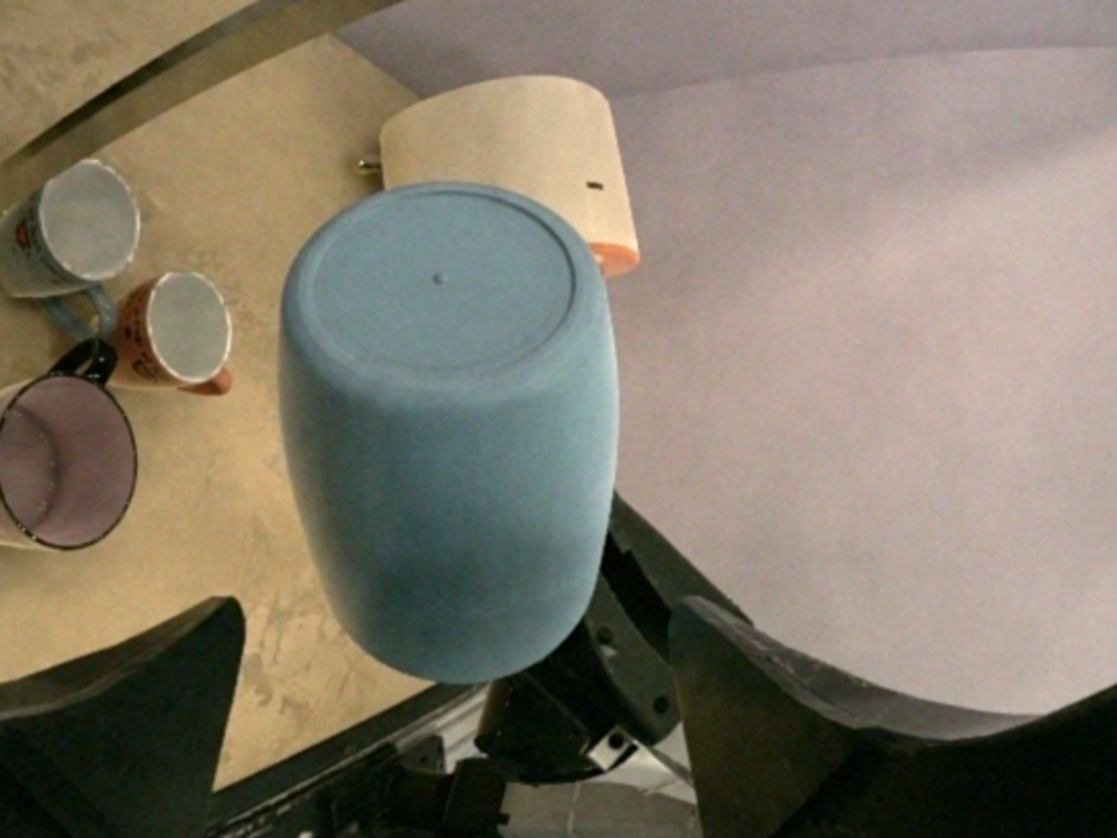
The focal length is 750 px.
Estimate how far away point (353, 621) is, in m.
0.174
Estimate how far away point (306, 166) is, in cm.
65.5
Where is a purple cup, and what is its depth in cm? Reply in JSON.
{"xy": [29, 488], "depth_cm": 38.8}
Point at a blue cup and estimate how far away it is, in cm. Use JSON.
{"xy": [429, 367], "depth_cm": 10.9}
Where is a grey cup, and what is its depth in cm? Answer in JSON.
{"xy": [78, 253], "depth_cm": 39.5}
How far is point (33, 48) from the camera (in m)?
0.382
